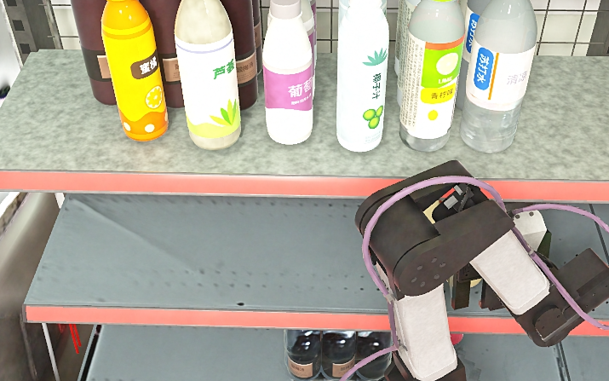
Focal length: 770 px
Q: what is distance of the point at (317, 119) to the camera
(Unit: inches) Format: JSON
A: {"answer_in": 41.4}
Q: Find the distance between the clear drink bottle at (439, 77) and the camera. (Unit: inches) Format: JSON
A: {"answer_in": 35.8}
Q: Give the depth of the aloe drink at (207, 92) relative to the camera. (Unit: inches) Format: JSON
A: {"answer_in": 36.8}
